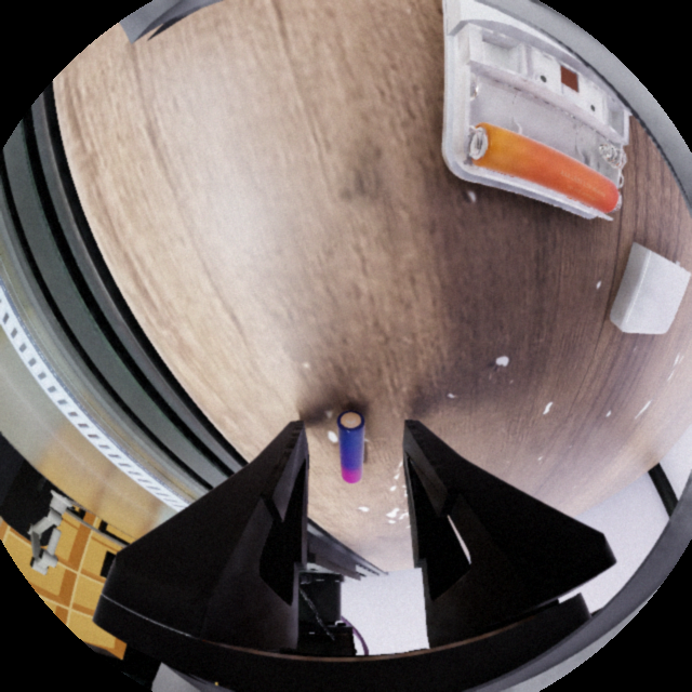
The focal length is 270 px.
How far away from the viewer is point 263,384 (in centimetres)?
9.3

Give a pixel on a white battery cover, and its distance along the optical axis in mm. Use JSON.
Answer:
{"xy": [643, 277], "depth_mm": 54}

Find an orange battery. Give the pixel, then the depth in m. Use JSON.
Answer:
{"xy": [537, 160], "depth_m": 0.036}

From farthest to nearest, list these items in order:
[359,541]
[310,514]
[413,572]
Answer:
[413,572], [359,541], [310,514]

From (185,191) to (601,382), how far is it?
0.628 ft

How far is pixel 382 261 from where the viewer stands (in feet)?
0.222

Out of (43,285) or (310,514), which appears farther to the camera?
(310,514)

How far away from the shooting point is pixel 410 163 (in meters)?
0.053

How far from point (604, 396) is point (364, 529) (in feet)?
0.671

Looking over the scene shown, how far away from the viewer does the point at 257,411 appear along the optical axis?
0.333 feet

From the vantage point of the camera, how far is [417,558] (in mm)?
63

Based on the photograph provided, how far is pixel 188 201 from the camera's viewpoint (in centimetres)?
5.6

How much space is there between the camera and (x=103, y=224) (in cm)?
5.5

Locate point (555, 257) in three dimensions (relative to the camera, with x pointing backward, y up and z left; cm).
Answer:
(-6.4, 2.7, -6.5)

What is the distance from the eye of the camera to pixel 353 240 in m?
0.064

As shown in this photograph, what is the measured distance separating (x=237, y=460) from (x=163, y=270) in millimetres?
99

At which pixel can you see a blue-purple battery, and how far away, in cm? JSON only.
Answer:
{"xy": [354, 443], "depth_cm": 9.6}

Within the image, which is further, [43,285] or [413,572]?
[413,572]

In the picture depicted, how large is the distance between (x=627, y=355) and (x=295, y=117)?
0.174 metres

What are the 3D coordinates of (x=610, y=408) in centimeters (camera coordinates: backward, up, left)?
(-11.4, -4.0, -17.1)
